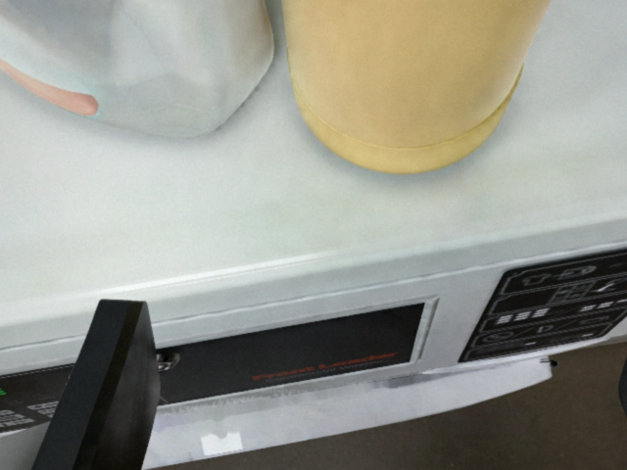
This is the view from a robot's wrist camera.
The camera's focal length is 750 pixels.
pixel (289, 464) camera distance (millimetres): 1379
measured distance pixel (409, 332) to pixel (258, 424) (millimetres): 234
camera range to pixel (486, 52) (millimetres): 223
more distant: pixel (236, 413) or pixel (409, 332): pixel (236, 413)
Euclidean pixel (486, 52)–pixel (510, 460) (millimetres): 1278
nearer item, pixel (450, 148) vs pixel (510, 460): pixel (450, 148)
